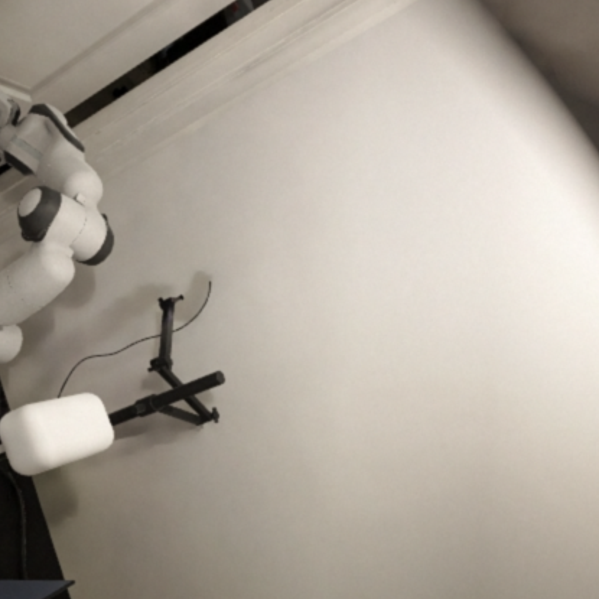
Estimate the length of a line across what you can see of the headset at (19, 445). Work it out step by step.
Actual size: about 9.5 cm
Edges: (9, 412), (29, 474)
Size in the image = sqrt((29 - 9)^2 + (474 - 412)^2) = 65 px
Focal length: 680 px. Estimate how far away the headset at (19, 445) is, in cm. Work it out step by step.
Depth = focal length * actual size / size in the image = 680 * 9.5 / 65 = 99.4 cm
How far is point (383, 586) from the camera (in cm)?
156.8
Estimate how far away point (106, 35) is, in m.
1.822
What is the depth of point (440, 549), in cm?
151.8
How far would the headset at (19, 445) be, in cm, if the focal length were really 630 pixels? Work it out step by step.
Depth = focal length * actual size / size in the image = 630 * 9.5 / 65 = 92.1 cm
